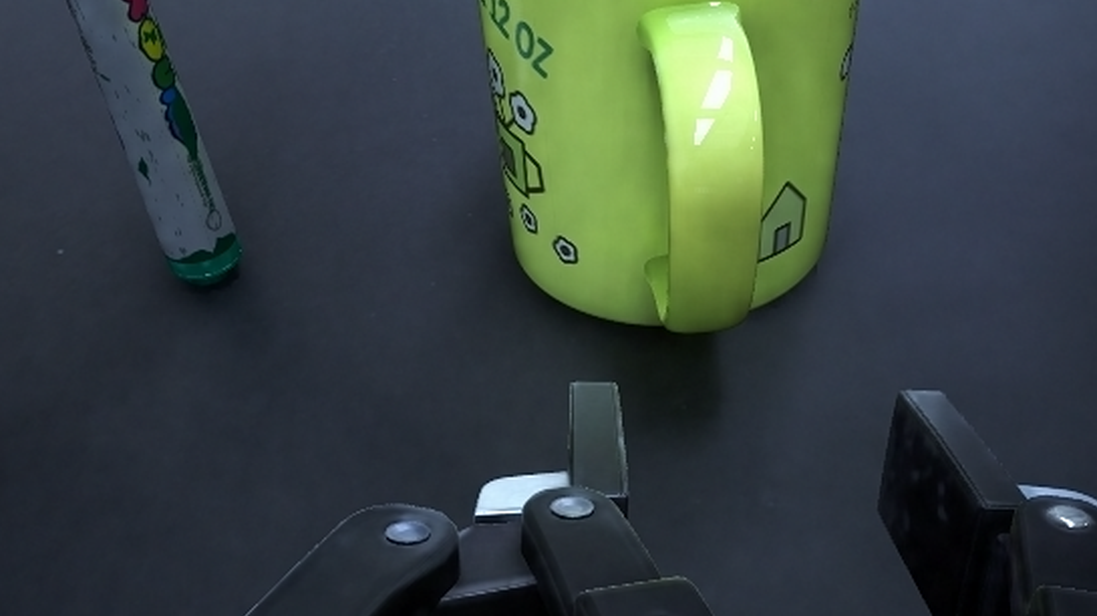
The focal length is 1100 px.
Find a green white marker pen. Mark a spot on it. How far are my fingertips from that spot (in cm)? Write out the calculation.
Where the fingertips would meet: at (746, 440), depth: about 17.3 cm
Green white marker pen: at (93, 1), depth: about 23.8 cm
Forward = object depth - fingertip depth = 23.8 - 17.3 = 6.5 cm
Right of the fingertips: about -13.0 cm
Down from the fingertips: about -9.5 cm
Distance = sqrt(forward^2 + right^2 + down^2) = sqrt(6.5^2 + (-13.0)^2 + (-9.5)^2) = 17.4 cm
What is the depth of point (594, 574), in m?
0.114
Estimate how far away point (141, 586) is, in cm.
22.7
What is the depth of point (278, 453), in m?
0.251
